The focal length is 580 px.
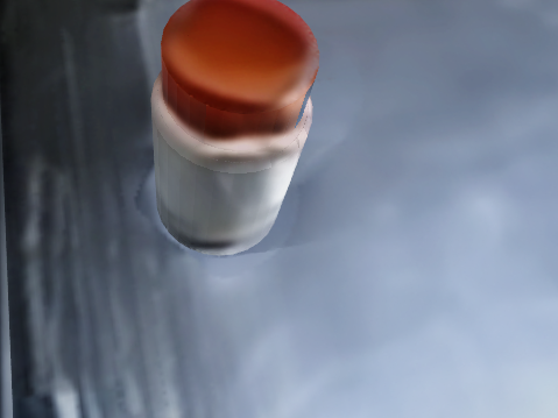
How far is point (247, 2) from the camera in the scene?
0.467ft

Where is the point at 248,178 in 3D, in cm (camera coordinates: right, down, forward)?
(-0.8, -0.8, 15.0)

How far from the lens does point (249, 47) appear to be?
0.136m

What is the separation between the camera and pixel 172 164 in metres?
0.153

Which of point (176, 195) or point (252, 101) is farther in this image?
point (176, 195)

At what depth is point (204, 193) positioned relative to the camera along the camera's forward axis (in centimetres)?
15.8

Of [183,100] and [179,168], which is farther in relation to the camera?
[179,168]

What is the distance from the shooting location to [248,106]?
0.129m

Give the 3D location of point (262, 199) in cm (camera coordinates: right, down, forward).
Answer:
(-0.5, -0.3, 16.5)

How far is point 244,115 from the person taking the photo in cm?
12.8

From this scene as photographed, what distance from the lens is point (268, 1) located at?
14.4 cm

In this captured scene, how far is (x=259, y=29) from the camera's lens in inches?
5.48

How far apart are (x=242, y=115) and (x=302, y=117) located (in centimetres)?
2.7

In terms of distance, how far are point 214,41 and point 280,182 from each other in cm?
4.5

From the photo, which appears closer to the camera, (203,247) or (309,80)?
(309,80)

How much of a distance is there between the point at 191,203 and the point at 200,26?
0.052 metres

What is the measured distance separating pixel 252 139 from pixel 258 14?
0.032 metres
